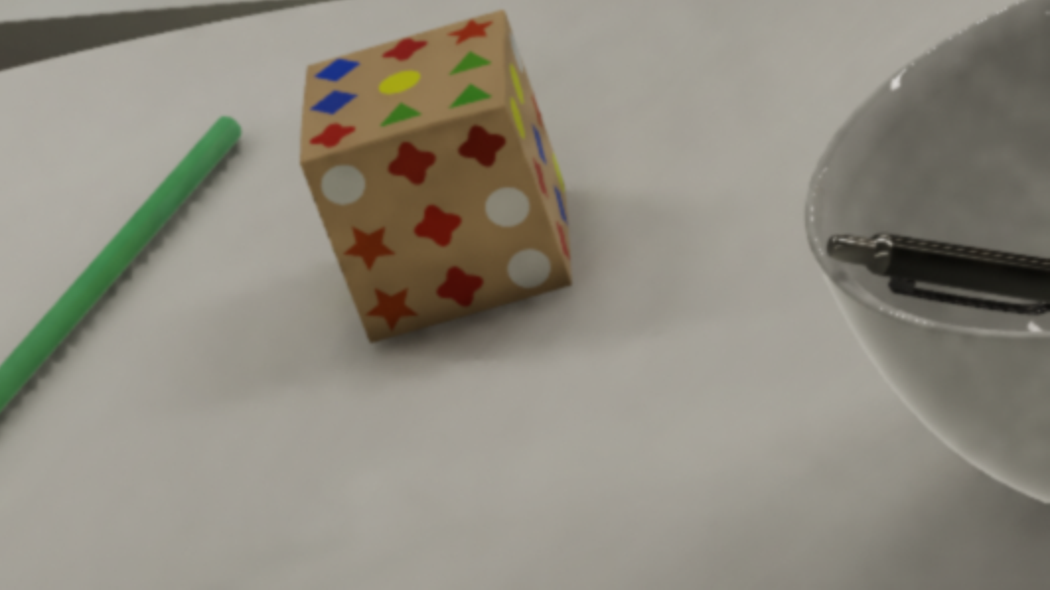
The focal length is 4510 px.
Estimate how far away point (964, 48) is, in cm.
98.2
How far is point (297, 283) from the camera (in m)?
1.166
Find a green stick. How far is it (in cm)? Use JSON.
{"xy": [97, 283], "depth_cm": 119.1}
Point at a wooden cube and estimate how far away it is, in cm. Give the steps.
Pixel: (399, 210)
Edges: (393, 41), (473, 313)
Span in the image = sqrt((473 - 393)^2 + (313 - 41)^2) = 284 px
Physical span: about 7.3 cm
Depth = focal length * physical span / span in the image = 4510 * 7.3 / 284 = 115.9 cm
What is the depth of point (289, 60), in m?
1.287
